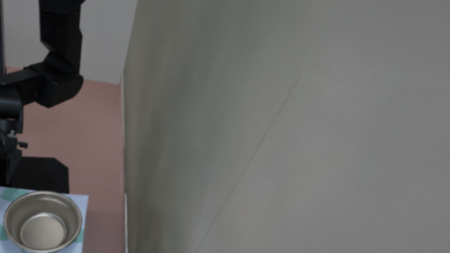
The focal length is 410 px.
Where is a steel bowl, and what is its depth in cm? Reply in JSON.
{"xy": [23, 217], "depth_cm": 104.6}
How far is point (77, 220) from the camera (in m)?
1.040
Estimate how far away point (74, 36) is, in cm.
106.5
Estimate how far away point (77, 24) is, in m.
1.042
